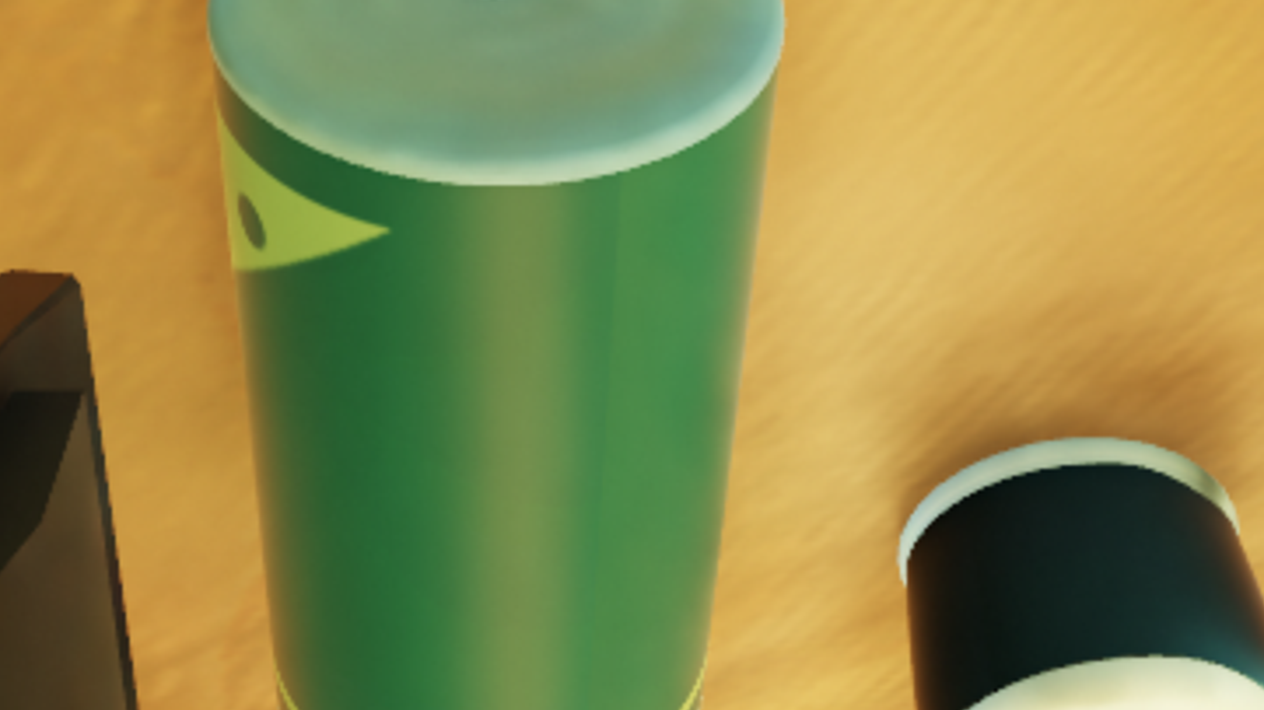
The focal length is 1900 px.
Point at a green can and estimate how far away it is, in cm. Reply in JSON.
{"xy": [575, 71], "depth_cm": 12.4}
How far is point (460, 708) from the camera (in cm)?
15.0
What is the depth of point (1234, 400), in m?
0.185
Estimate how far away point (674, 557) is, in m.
0.149
